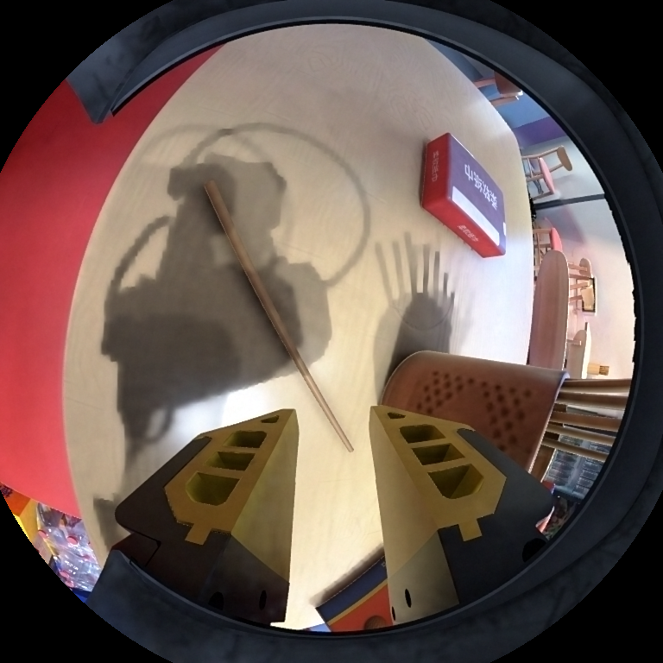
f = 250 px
(1) What's the camera depth reading for the surface at x=264, y=170?
a: 15 centimeters
b: 26 centimeters
Solution: a
(2) Please determine whether the surface at x=391, y=179 is closer to the camera than the surface at x=188, y=261.
a: No
b: Yes
Solution: a
(3) Find the distance between the surface at x=264, y=170 and the surface at x=188, y=261.
a: 8 centimeters
b: 4 centimeters
Solution: a
(4) Depth to the surface at x=314, y=106, please.
a: 31 centimeters
b: 16 centimeters
Solution: b
(5) Looking at this photo, what's the depth of the surface at x=198, y=259?
a: 7 centimeters
b: 24 centimeters
c: 13 centimeters
d: 44 centimeters
Solution: c
(6) Let me know the depth of the surface at x=508, y=192.
a: 16 centimeters
b: 34 centimeters
Solution: b
(7) Quick one: depth of the surface at x=291, y=476?
a: 26 centimeters
b: 49 centimeters
c: 14 centimeters
d: 8 centimeters
Solution: d
(8) What's the 3D distance the surface at x=508, y=192 to the surface at x=391, y=179?
a: 33 centimeters
b: 18 centimeters
c: 10 centimeters
Solution: a
